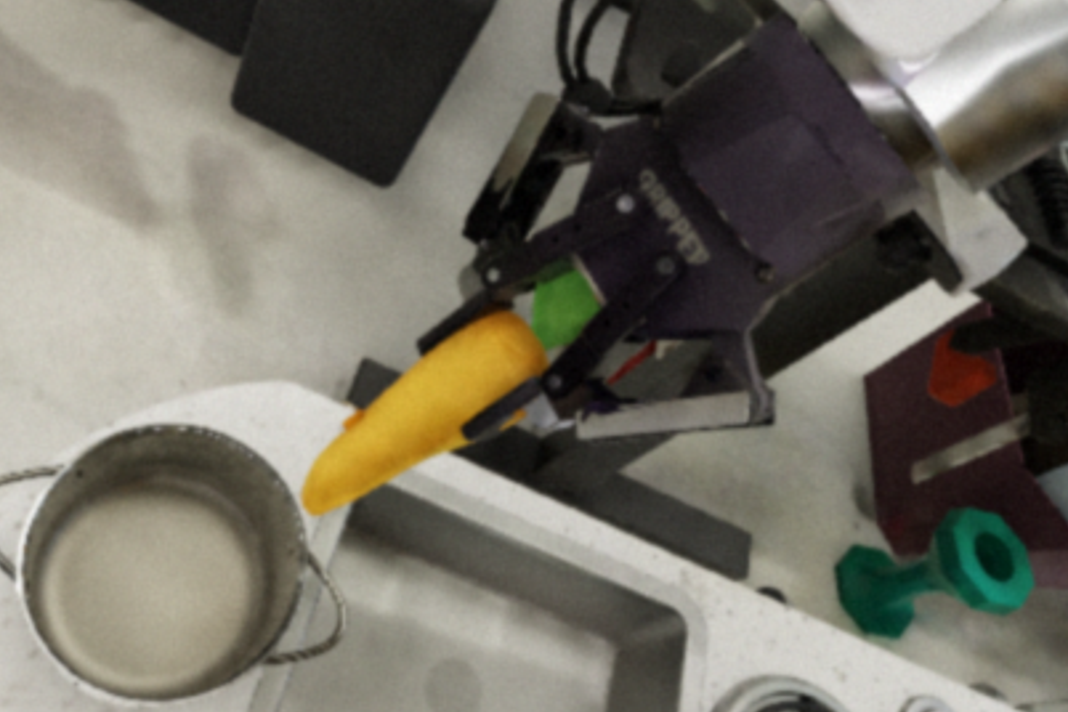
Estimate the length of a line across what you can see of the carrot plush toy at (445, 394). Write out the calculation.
Actual size ≈ 3.0 cm
Opposite edges: (419, 361), (467, 421)
Apparent size = √((467 − 419)² + (421 − 361)²) = 77 px
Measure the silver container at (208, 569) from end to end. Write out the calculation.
Actual size ≈ 13.8 cm
Opposite edges: (24, 617), (300, 511)
Apparent size = √((300 − 24)² + (617 − 511)²) = 296 px
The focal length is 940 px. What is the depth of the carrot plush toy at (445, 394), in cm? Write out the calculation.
Distance = focal length × actual size ÷ apparent size = 940 × 3.0 ÷ 77 = 36.6 cm
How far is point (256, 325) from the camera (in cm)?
120.6
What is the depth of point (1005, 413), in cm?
126.6
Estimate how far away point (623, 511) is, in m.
1.236
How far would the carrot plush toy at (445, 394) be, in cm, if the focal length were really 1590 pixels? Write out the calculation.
Distance = focal length × actual size ÷ apparent size = 1590 × 3.0 ÷ 77 = 61.9 cm
